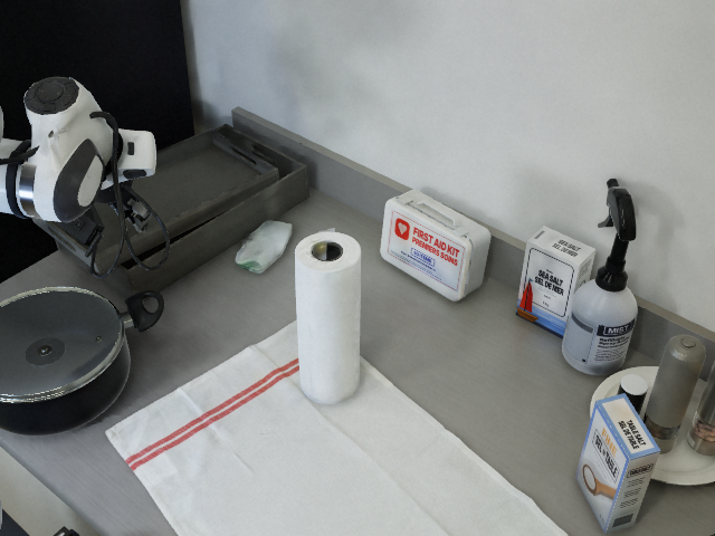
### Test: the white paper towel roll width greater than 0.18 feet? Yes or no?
yes

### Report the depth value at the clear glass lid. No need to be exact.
4 feet

